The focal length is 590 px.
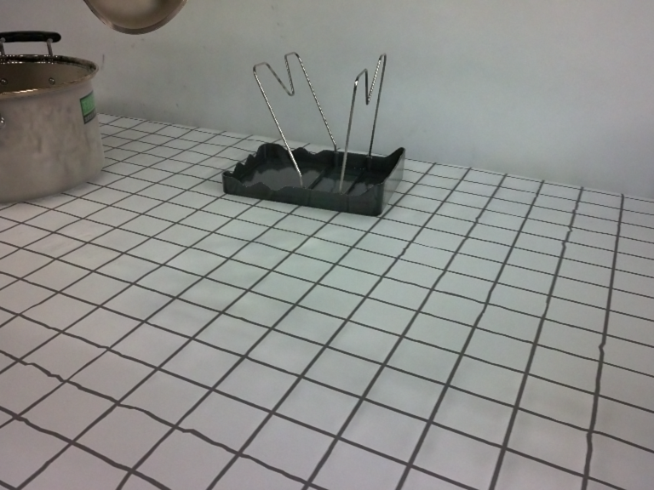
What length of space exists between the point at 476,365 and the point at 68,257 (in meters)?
0.386

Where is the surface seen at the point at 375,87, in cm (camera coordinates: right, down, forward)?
(6.5, -21.5, 80.8)

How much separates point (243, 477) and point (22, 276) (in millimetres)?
314

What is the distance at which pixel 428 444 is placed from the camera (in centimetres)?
36.7

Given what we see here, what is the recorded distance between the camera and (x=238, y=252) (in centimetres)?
58.1

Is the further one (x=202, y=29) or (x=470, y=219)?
(x=202, y=29)

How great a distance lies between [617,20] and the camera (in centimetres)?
66.9

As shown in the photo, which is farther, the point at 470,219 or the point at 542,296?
the point at 470,219

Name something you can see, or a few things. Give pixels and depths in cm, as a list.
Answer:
- black rack (282,182): 73.8 cm

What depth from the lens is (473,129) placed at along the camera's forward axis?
2.567 feet

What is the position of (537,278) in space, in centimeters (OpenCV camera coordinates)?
(19.4, 3.1, 54.8)

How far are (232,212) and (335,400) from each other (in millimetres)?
320

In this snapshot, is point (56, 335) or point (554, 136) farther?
point (554, 136)

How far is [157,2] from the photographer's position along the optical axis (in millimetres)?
674

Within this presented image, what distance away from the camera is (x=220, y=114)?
3.014 ft

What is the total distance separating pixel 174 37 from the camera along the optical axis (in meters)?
0.892

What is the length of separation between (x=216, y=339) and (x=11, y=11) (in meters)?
0.827

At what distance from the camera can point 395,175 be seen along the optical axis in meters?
0.709
